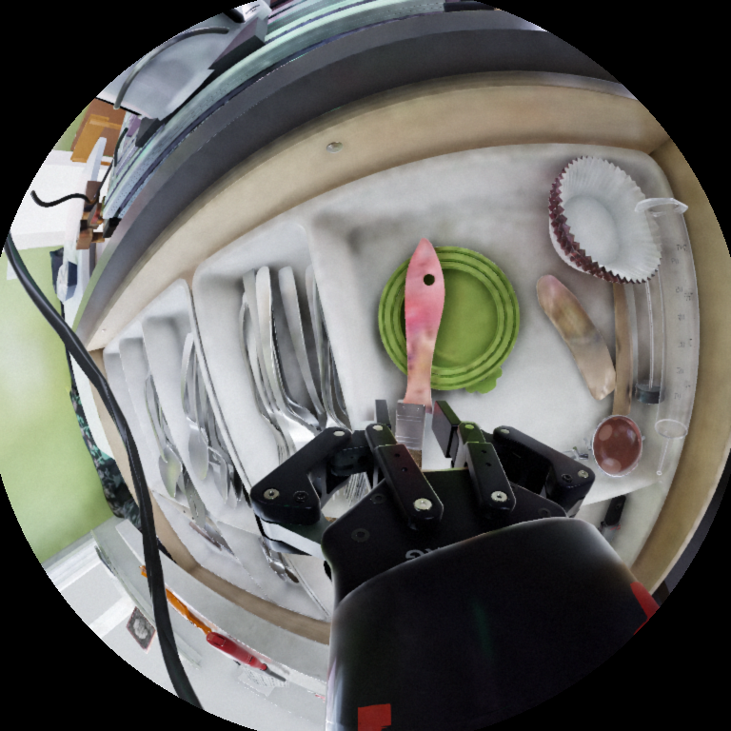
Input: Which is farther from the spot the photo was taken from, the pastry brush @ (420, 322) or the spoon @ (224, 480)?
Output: The spoon
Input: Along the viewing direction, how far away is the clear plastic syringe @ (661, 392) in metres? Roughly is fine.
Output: 0.09 meters
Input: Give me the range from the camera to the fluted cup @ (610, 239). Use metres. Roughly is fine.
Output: 0.10 meters
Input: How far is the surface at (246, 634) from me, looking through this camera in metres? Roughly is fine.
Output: 0.14 meters
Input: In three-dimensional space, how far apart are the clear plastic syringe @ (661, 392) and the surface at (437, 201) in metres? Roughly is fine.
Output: 0.19 meters
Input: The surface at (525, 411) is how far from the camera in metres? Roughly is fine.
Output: 0.16 meters
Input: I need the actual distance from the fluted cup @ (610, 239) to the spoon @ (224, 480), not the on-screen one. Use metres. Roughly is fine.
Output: 0.43 meters
